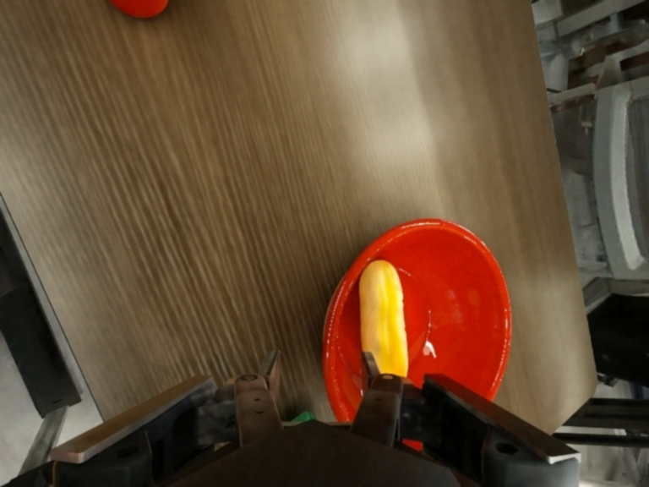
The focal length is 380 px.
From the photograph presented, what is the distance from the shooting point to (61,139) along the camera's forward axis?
19.9 cm

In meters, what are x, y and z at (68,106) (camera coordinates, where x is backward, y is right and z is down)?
(-0.200, -0.134, -0.071)

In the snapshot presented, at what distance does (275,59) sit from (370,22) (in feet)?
0.285

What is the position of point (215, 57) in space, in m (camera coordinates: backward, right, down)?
(-0.234, -0.067, -0.113)

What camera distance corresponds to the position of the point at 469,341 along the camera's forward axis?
303 millimetres

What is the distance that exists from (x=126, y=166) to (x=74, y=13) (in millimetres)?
81

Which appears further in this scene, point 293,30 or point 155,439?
point 293,30

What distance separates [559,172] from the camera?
1.310 feet

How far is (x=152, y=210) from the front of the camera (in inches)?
8.67

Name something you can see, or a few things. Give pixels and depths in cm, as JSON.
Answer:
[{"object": "yellow bread roll", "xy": [382, 325], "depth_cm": 26.4}]

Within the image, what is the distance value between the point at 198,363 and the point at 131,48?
0.186 metres

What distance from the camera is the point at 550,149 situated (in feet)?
1.285

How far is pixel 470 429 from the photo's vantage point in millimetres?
124

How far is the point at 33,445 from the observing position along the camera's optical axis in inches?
11.81

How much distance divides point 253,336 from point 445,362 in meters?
0.158

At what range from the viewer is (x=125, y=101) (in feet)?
0.696

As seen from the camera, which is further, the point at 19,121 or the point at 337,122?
the point at 337,122

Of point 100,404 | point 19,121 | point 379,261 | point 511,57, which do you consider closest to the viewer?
point 19,121
